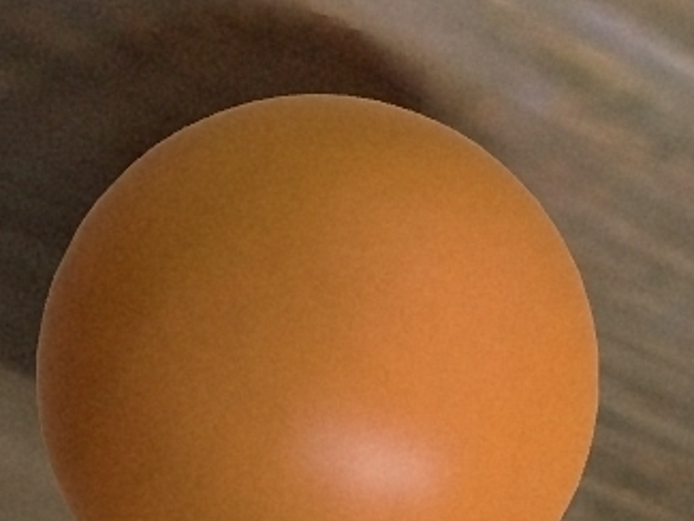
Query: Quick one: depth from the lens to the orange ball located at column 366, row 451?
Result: Approx. 23cm.
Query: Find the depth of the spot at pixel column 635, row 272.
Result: Approx. 30cm.
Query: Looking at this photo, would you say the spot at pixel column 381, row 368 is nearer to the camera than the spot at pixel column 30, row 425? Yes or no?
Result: Yes.
